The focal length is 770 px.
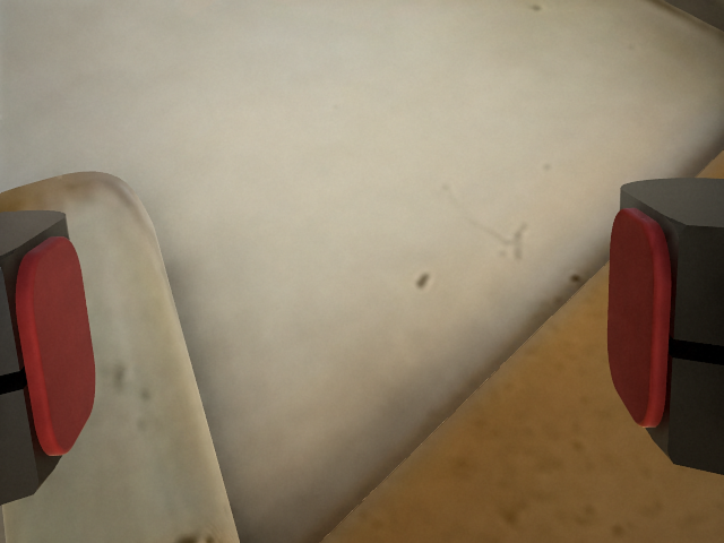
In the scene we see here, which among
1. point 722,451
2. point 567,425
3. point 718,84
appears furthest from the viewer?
point 718,84

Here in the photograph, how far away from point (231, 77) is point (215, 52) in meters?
0.017

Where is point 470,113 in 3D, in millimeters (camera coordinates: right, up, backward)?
(40, 59, -289)

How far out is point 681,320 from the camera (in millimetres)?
114

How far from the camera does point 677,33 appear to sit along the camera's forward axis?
0.305 m

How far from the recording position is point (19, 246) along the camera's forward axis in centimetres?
11.9

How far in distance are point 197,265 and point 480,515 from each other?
126 millimetres

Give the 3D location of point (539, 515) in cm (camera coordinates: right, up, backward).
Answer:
(4.3, -6.0, -18.9)

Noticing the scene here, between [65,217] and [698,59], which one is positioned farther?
[698,59]

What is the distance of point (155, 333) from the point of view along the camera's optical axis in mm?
199

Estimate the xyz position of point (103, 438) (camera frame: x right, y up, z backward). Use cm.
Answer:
(-5.9, -3.8, -17.7)

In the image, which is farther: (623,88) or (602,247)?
(623,88)

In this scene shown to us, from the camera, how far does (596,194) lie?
0.265 metres

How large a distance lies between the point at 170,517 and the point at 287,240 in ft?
0.377

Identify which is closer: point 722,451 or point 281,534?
point 722,451

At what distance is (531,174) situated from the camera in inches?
10.66

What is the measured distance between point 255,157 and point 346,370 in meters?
0.094

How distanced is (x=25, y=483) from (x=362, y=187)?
6.84 inches

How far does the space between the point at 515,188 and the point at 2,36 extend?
0.746 feet

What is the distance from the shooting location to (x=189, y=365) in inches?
8.51

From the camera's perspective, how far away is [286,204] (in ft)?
0.888

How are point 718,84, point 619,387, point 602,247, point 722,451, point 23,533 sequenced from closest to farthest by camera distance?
1. point 722,451
2. point 619,387
3. point 23,533
4. point 602,247
5. point 718,84

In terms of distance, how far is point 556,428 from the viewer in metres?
0.200
